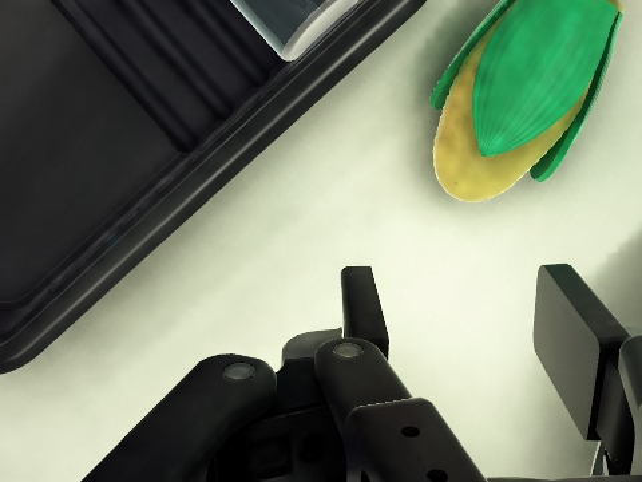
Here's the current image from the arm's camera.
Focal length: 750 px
If I'm looking through this camera, how far away is the spot at pixel column 555, row 435 in millimeters?
Answer: about 274 millimetres
I need to know which of the spot at pixel column 618, row 328 and the spot at pixel column 455, row 114 is farther from the camera.
Answer: the spot at pixel column 455, row 114
Measure the spot at pixel column 455, row 114 to the spot at pixel column 577, row 228, straight line. (Unit: millimeters)
Answer: about 66 millimetres
